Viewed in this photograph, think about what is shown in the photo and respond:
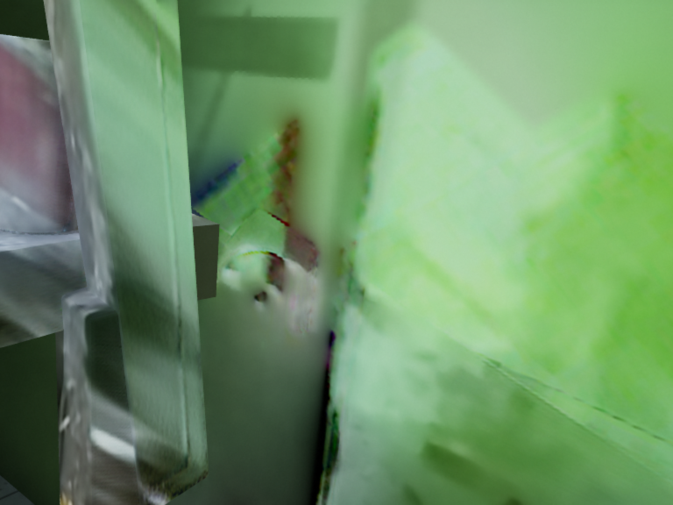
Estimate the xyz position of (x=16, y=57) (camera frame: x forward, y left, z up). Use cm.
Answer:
(27.4, 13.9, 8.4)

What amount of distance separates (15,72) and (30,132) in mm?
27

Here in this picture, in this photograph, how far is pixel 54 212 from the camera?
0.998ft

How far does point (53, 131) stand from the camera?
290 mm

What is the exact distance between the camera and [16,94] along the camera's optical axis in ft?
0.917

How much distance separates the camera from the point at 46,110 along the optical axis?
0.935ft

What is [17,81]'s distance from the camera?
27.8cm

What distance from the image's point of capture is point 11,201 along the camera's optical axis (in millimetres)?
297

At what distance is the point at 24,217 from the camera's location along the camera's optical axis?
0.983 ft

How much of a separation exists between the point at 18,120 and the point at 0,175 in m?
0.029

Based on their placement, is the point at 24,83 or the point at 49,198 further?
the point at 49,198

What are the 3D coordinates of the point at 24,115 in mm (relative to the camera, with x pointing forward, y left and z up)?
(283, 140, 61)

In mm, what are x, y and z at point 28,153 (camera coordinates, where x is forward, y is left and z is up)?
(289, 142, 45)

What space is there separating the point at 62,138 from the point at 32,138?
0.013 m

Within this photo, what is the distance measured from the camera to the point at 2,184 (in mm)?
295

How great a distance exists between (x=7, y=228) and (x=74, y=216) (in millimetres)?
31

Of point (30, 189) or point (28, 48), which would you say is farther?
point (30, 189)

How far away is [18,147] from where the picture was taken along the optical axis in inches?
11.34

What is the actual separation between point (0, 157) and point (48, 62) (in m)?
0.050
